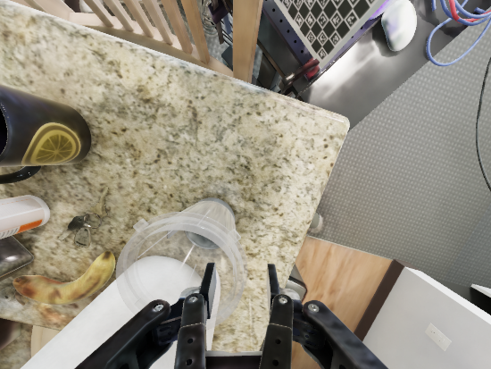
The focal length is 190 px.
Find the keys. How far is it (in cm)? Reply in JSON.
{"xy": [84, 238], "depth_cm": 30.2}
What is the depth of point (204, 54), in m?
0.420
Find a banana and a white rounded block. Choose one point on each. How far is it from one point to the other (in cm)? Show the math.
Banana: pixel (47, 288), depth ~ 29.8 cm
White rounded block: pixel (396, 20), depth ~ 39.9 cm
Difference across the image ~ 82.5 cm
Depth difference = 39.9 - 29.8 = 10.1 cm
Distance = sqrt(difference across the image**2 + depth difference**2) = sqrt(82.5**2 + 10.1**2) = 83.1 cm
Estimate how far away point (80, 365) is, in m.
0.077
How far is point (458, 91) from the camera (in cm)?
114.4
